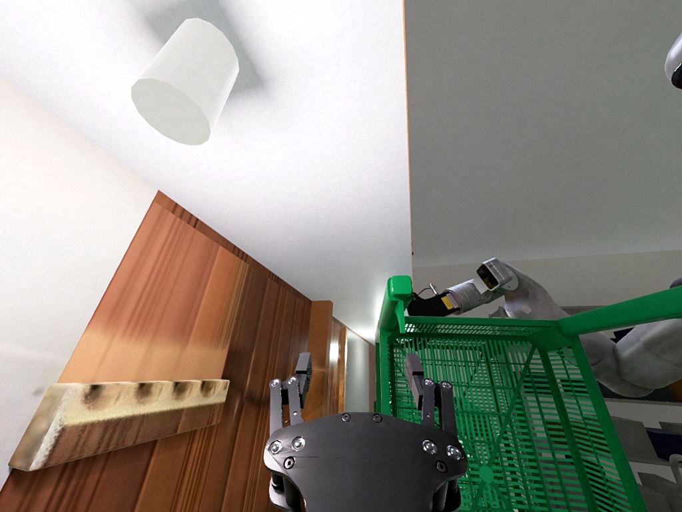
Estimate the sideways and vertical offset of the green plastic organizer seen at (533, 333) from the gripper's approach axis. The gripper should go 288mm right and 93mm down.
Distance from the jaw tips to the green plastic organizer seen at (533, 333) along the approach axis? Close to 184mm.
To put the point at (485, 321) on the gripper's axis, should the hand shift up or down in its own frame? It's down in the gripper's frame.
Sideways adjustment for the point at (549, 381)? For the point at (549, 381): 302mm right.
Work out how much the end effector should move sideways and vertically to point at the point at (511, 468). Correction is 216mm right and 239mm down.
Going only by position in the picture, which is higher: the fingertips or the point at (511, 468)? In the picture, the fingertips appear higher than the point at (511, 468).
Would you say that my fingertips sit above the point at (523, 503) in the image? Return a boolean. True.
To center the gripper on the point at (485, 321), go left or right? From what I can see, right.
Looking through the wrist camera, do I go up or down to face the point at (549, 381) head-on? Go down to aim at the point at (549, 381).
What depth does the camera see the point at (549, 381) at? Depth: 351mm.
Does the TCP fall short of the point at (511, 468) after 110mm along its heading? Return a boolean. False
